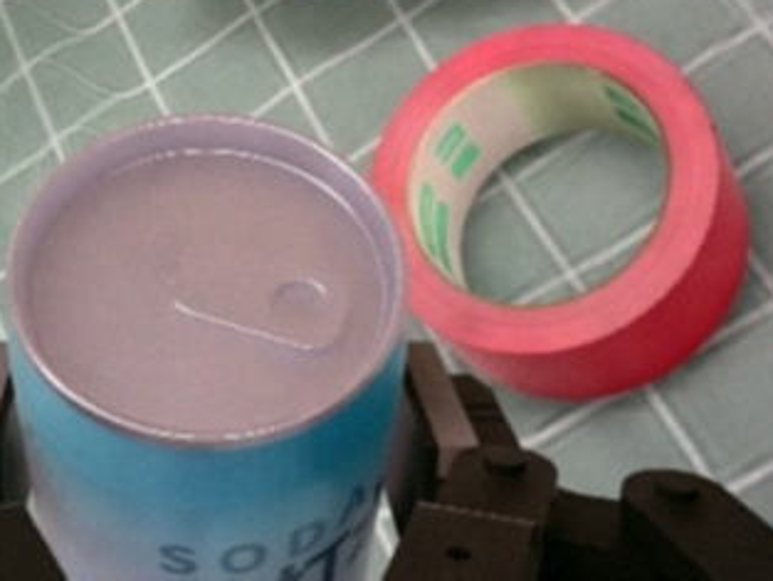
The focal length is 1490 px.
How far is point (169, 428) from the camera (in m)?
0.17
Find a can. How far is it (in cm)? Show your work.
Pixel: (151, 297)
Edges: (7, 347), (406, 347)
Span in pixels = 406 - 7 = 399 px
Physical span ~ 4.9 cm
Depth = focal length * physical span / span in pixels = 1490 * 4.9 / 399 = 18.3 cm
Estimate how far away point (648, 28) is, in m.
0.48
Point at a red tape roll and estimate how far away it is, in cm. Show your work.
Pixel: (574, 82)
Edges: (508, 32), (619, 393)
Span in pixels = sqrt((619 - 508)**2 + (393 - 32)**2) = 378 px
Physical span ~ 10.9 cm
Depth = focal length * physical span / span in pixels = 1490 * 10.9 / 378 = 43.0 cm
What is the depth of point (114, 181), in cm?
19.7
